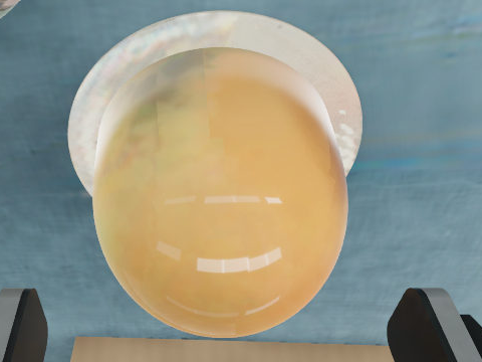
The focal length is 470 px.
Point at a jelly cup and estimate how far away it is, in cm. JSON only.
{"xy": [202, 156], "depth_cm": 10.2}
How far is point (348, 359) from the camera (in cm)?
22.8
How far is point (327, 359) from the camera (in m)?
0.227
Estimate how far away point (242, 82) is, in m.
0.114
